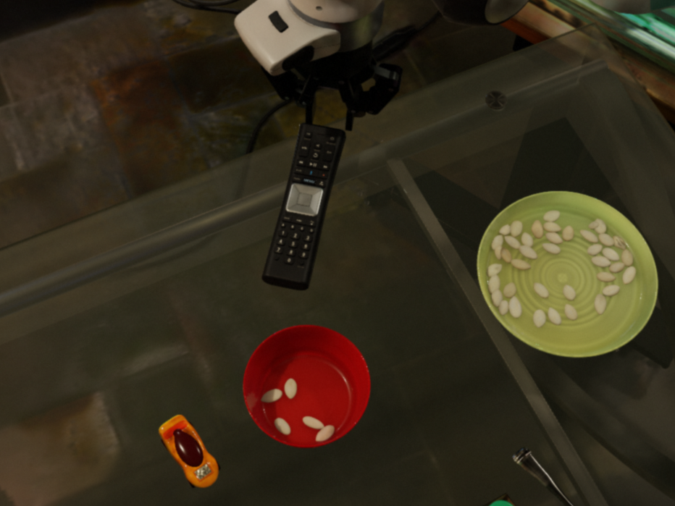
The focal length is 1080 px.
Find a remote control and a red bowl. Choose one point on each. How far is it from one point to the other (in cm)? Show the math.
Remote control: pixel (308, 159), depth ≈ 115.6 cm
Red bowl: pixel (305, 350), depth ≈ 106.9 cm
Gap across the image ≈ 19.1 cm
Depth gap = 115.6 - 106.9 = 8.7 cm
Distance = sqrt(gap across the image^2 + depth gap^2) = sqrt(19.1^2 + 8.7^2) = 21.0 cm
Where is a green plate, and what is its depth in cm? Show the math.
Pixel: (573, 255)
Opposite edges: (503, 209), (632, 339)
Size in the image = sqrt((632 - 503)^2 + (339 - 209)^2) = 183 px
True size ≈ 18.6 cm
Depth = focal length * true size / size in the image = 1080 * 18.6 / 183 = 109.8 cm
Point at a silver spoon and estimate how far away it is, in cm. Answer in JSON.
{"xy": [529, 460], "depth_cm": 103.1}
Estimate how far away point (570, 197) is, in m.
1.155
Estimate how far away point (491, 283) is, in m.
1.114
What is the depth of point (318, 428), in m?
1.037
